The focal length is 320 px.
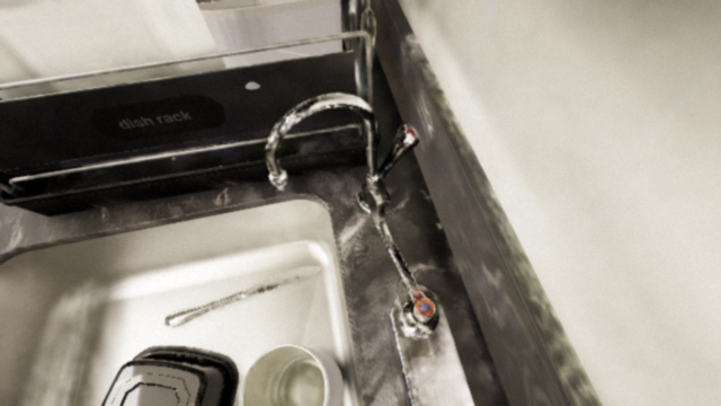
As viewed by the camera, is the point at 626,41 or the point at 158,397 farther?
the point at 158,397

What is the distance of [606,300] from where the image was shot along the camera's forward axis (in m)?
0.158

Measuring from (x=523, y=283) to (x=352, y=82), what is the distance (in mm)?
215

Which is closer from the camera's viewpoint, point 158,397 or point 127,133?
point 127,133

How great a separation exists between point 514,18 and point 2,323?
59.7cm

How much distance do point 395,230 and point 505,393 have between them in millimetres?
175

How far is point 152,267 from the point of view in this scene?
1.548ft

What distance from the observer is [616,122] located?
134 millimetres

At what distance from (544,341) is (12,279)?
22.17 inches

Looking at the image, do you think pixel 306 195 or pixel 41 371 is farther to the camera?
pixel 41 371

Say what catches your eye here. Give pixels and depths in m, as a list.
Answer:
- black dish rack [178, 123]: 0.294 m
- small filtered water tap [277, 173]: 0.254 m
- table knife [179, 317]: 0.442 m

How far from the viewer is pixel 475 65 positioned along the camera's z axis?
240 millimetres

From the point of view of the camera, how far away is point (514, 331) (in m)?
0.227

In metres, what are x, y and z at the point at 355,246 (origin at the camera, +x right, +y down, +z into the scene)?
(-0.005, 0.047, 0.342)

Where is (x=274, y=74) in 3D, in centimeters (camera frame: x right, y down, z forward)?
(-7.3, -10.9, 26.9)

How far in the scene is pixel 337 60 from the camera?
0.267m

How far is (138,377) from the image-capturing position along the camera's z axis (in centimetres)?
36.7

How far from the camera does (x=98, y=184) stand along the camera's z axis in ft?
1.255
